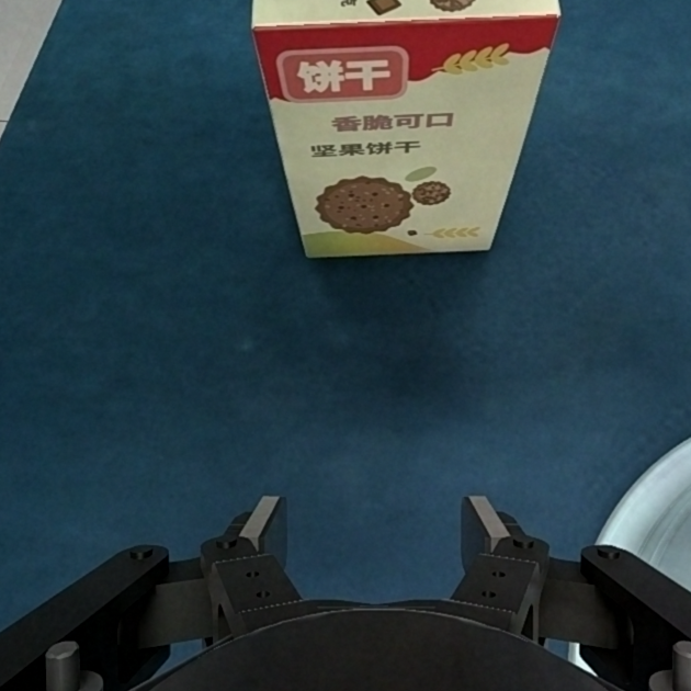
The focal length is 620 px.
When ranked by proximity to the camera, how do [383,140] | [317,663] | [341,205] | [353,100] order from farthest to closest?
[341,205], [383,140], [353,100], [317,663]

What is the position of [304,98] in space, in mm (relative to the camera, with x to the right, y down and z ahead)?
(-15, -90, 225)

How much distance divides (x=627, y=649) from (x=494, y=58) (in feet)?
0.596

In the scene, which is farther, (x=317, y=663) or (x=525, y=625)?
(x=525, y=625)

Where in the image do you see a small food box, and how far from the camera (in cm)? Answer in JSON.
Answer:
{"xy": [425, 99], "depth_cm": 22.6}

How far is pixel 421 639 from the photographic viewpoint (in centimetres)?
5.8

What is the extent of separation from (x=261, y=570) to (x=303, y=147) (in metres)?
0.179

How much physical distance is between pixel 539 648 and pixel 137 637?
0.106 meters

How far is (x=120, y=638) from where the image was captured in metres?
0.140

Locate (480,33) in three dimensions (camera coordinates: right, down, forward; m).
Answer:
(0.044, -0.102, 0.199)

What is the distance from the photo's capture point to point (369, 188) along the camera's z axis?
0.277m

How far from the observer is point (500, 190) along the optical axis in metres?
0.279

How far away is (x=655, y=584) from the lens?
12.4 centimetres

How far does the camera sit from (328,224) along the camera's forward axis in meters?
0.304

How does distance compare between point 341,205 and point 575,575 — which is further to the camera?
point 341,205

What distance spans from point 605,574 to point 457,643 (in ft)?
0.282

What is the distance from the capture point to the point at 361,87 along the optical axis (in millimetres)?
220

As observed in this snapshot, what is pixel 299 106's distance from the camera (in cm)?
22.9
